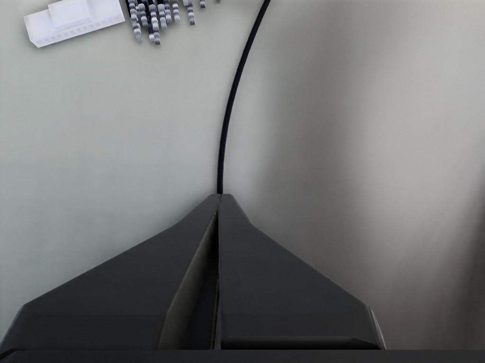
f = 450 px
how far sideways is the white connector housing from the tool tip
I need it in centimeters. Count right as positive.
-5.4
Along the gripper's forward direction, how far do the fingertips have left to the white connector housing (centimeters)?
3.1
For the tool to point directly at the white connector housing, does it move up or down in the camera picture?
up
